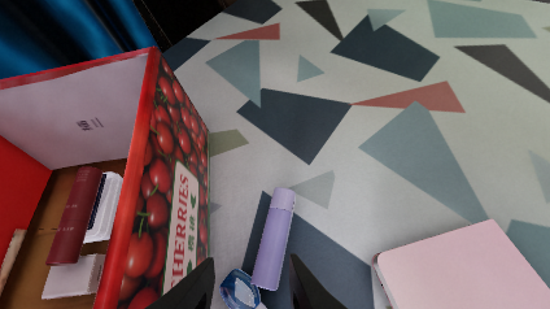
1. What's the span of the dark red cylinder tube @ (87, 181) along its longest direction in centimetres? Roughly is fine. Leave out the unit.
10
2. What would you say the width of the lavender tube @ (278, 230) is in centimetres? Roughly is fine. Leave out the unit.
2
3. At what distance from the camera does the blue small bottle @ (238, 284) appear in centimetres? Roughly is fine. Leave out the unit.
18
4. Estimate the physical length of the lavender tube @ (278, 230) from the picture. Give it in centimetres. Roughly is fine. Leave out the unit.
8
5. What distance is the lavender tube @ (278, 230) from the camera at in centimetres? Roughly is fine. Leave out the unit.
18
